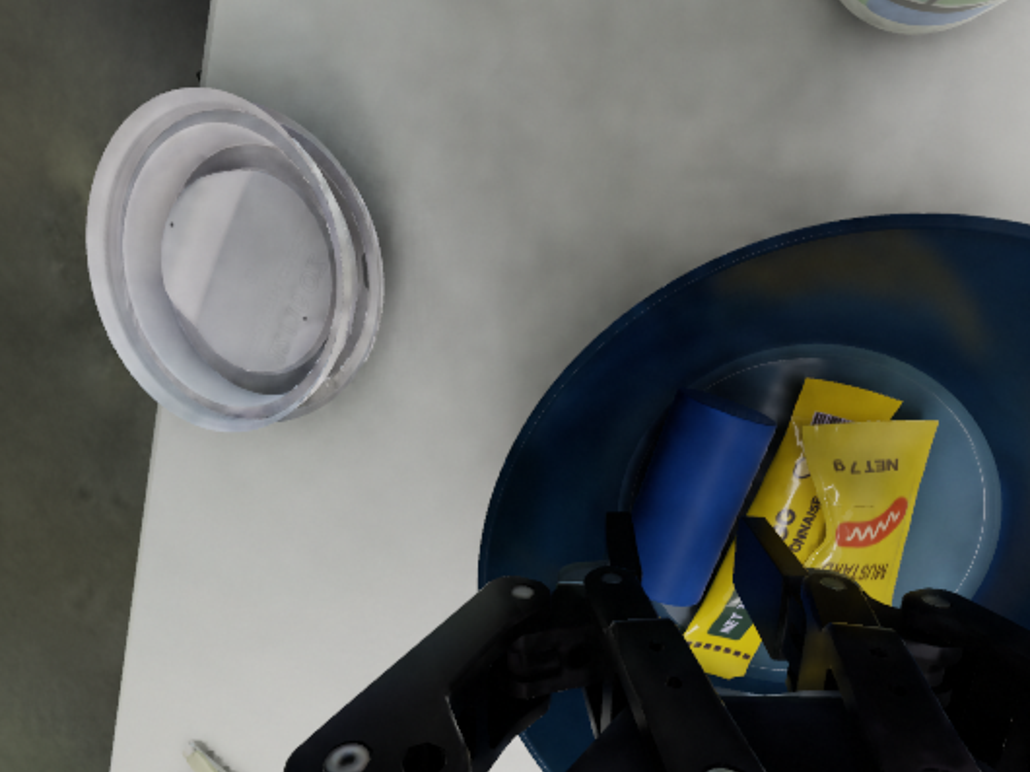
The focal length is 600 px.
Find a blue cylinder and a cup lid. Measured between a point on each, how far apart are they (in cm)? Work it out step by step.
Blue cylinder: at (706, 426), depth ≈ 16.1 cm
Cup lid: at (212, 327), depth ≈ 19.4 cm
Offset across the image ≈ 15.6 cm
Depth offset = 19.4 - 16.1 = 3.3 cm
Straight-line distance = sqrt(offset across the image^2 + depth offset^2) = sqrt(15.6^2 + 3.3^2) = 15.9 cm
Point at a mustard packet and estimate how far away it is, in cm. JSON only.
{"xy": [867, 512], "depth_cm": 17.8}
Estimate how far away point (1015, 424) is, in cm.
16.4
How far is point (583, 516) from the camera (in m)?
0.18
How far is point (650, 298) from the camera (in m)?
0.12
